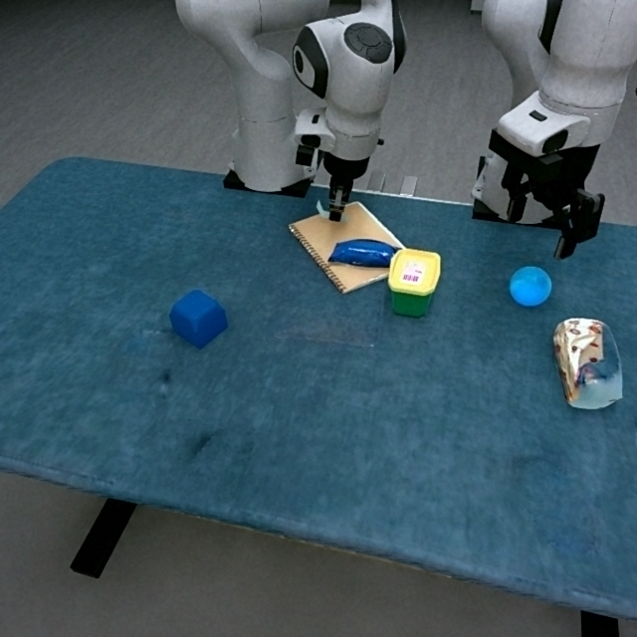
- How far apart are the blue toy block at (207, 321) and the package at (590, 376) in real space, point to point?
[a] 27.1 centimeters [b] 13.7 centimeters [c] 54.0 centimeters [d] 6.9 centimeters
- [c]
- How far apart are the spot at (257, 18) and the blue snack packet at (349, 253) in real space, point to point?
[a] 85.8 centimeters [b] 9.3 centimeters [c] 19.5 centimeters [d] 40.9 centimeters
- [d]
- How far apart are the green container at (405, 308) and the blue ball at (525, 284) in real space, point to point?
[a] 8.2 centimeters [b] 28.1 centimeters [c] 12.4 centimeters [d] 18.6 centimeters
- [d]
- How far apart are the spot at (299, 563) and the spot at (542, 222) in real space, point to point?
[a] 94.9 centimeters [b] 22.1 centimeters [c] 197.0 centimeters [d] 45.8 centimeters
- [a]
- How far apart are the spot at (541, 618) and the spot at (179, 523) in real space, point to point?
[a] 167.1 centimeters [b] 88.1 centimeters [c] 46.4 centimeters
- [b]
